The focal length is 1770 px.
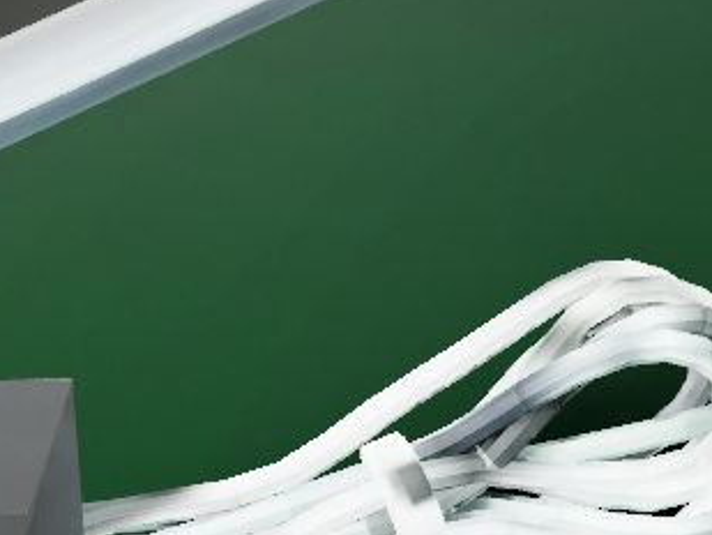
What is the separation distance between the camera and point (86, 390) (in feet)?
0.972

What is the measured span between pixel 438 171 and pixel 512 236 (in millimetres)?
27

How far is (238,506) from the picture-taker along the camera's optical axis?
224 mm

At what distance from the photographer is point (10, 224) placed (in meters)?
0.346

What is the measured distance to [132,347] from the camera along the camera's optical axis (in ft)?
0.992

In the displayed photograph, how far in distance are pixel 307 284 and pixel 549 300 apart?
0.072 m

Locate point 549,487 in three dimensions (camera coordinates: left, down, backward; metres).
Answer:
(-0.025, 0.028, -0.229)

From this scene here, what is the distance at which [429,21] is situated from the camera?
0.363 m

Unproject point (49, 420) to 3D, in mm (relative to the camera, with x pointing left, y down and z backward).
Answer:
(18, 9, -100)

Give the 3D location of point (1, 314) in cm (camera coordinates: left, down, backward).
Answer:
(6.5, 0.9, -32.2)

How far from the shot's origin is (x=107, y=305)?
31.5 cm

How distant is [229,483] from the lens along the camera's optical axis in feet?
0.736

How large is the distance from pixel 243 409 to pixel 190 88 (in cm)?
10.8

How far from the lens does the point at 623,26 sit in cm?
34.1

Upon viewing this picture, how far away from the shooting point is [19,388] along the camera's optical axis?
0.106 meters

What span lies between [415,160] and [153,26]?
87mm
